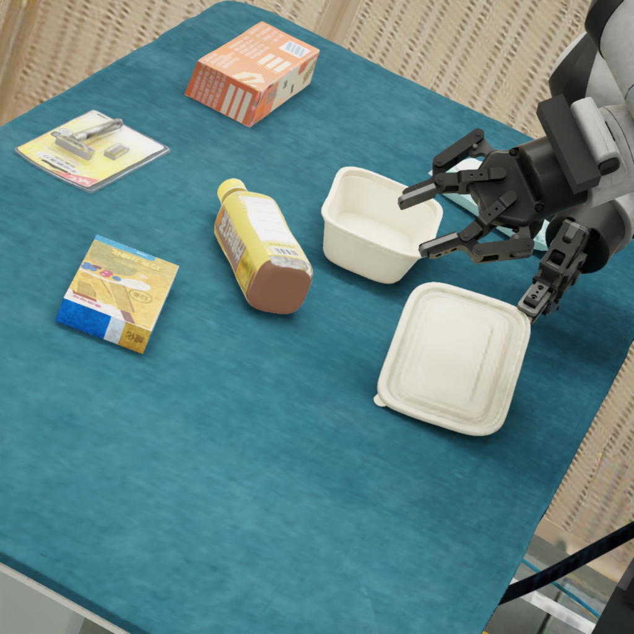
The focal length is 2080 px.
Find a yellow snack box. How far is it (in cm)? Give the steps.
Pixel: (134, 283)
Edge pixels: (74, 277), (161, 310)
Span in the image = sqrt((161 - 74)**2 + (310 - 277)**2) = 93 px
Actual span ~ 8.8 cm
Depth = focal length * actual span / span in the image = 2080 * 8.8 / 93 = 196.8 cm
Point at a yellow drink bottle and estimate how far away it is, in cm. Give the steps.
Pixel: (270, 269)
Edge pixels: (232, 267), (294, 236)
Span in the image = sqrt((294 - 232)**2 + (267 - 236)**2) = 69 px
Actual span ~ 7.1 cm
Depth = focal length * actual span / span in the image = 2080 * 7.1 / 69 = 214.0 cm
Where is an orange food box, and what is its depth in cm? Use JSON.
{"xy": [219, 83], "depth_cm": 250.8}
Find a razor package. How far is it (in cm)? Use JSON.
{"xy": [75, 154], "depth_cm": 224.7}
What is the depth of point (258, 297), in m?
2.09
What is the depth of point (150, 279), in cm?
202.2
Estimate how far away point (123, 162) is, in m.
2.29
